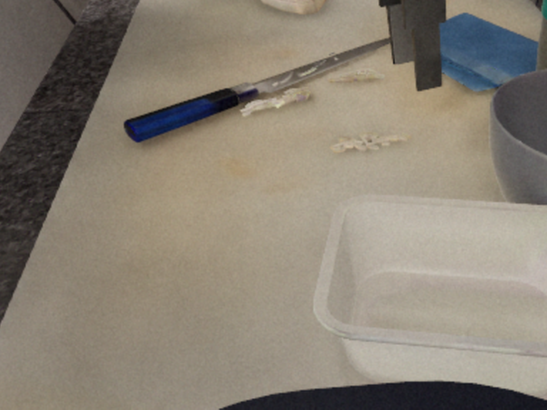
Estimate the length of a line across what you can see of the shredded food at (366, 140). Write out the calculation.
Actual size ≈ 6.4 cm
Edges: (339, 143), (409, 136)
Apparent size = √((409 − 339)² + (143 − 136)²) = 70 px
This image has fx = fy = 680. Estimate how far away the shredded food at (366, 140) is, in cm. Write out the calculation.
Distance = focal length × actual size ÷ apparent size = 680 × 6.4 ÷ 70 = 62.2 cm
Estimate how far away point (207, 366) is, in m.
0.392
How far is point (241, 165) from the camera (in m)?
0.563
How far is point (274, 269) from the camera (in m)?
0.459
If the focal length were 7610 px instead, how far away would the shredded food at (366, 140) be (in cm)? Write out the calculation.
Distance = focal length × actual size ÷ apparent size = 7610 × 6.4 ÷ 70 = 695.8 cm
